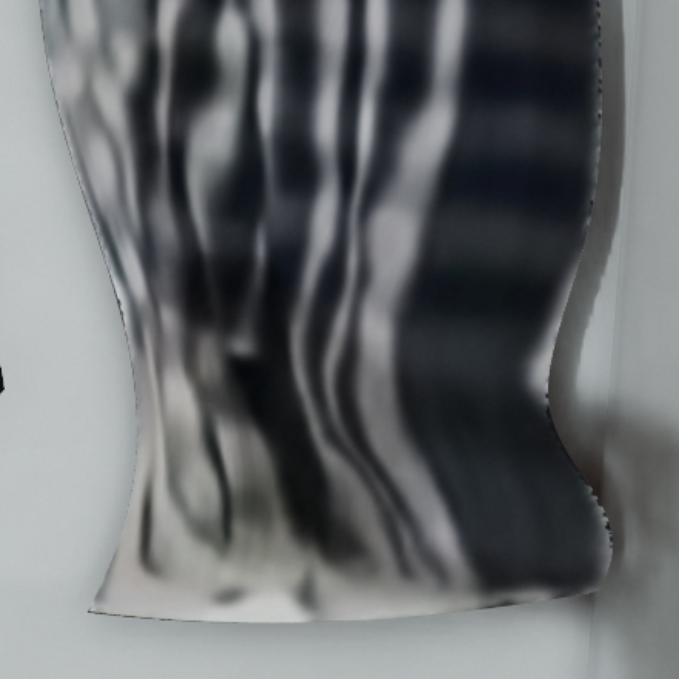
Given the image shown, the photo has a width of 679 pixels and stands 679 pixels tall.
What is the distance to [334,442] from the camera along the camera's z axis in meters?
0.169

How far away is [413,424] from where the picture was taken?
0.539 feet

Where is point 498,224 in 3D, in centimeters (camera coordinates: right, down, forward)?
(2.6, -1.9, 16.4)

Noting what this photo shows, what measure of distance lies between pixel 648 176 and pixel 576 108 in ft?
0.064

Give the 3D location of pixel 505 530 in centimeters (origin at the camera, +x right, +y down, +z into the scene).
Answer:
(2.7, 3.1, 16.3)

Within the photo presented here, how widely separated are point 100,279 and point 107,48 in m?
0.041

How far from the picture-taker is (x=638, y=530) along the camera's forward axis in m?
0.168

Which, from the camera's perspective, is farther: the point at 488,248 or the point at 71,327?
the point at 71,327

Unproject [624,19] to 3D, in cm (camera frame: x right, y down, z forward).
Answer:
(5.3, -5.9, 18.5)

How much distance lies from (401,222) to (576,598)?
0.076m

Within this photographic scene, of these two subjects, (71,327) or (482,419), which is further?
(71,327)

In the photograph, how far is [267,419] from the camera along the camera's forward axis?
0.566 feet

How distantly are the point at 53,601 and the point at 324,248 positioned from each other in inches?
3.21

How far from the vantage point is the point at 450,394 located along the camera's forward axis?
0.165m

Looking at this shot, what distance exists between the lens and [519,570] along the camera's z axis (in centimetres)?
16.4

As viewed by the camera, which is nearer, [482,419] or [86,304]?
[482,419]

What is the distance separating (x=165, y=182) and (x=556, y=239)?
0.067 m

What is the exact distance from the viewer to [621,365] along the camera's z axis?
180 millimetres

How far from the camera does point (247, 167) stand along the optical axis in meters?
0.172

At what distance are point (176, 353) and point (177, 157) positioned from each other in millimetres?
33

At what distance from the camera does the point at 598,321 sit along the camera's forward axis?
0.603ft
